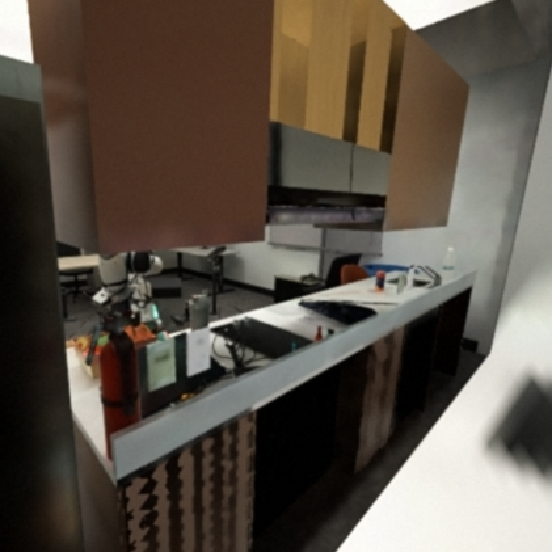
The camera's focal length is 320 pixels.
- the depth at the red fire extinguisher at [122, 409]? Measure in centimeters.
- 64.6 cm
- Assess if the spot at [342, 8] is at a larger distance from the camera than the spot at [8, 375]. Write 1 for yes and 0 for no.
- 1
- Let me know the depth of the spot at [127, 46]. Measure in centimeters.
- 52.2 cm
